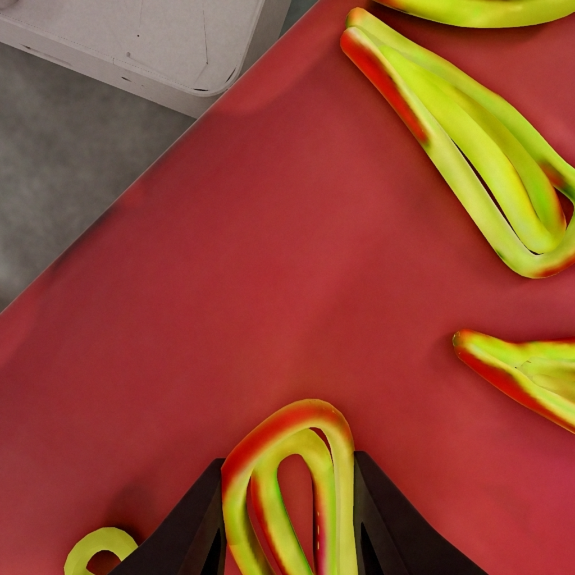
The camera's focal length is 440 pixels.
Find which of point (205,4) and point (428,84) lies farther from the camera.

point (205,4)

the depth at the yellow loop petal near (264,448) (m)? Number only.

0.094

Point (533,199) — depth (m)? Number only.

0.106

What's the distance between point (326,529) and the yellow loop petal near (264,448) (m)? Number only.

0.027

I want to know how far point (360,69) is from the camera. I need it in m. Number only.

0.102

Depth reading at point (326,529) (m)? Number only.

0.102

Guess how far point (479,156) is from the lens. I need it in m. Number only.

0.099

